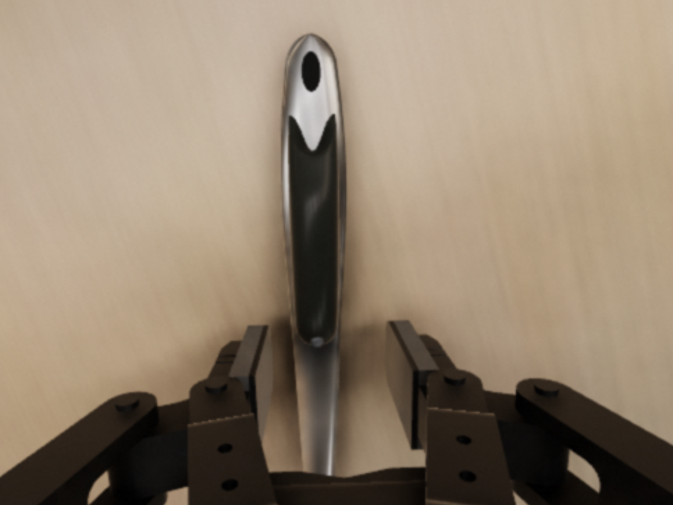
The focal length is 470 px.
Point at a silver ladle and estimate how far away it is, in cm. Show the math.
Position in the image: (314, 249)
Edges: (285, 254), (344, 254)
Apparent span = 344 - 285 = 59 px
True span ~ 1.9 cm
Distance from the camera = focal length * true span / apparent span = 470 * 1.9 / 59 = 15.1 cm
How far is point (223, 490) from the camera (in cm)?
6.9
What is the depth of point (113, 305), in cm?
16.2
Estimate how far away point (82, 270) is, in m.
0.159
